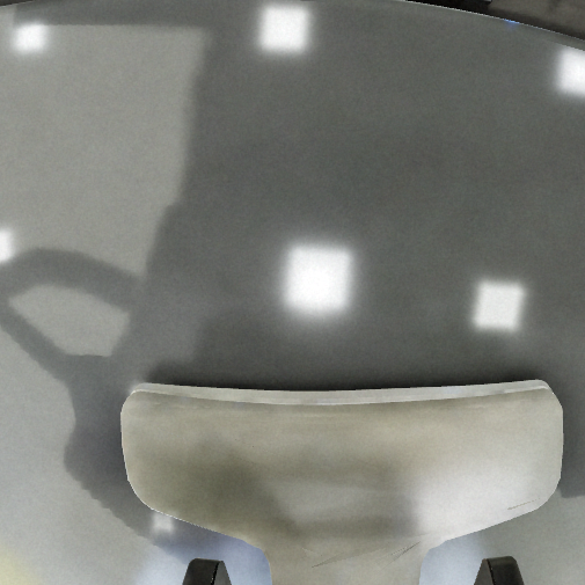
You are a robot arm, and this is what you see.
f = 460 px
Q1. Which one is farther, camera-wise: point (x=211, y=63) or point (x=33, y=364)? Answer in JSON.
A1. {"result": "point (x=33, y=364)"}

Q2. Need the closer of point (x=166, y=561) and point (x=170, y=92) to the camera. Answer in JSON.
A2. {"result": "point (x=170, y=92)"}

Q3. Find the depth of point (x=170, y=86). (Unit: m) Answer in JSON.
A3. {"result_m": 0.076}

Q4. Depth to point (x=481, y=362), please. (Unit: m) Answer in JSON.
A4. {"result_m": 0.086}

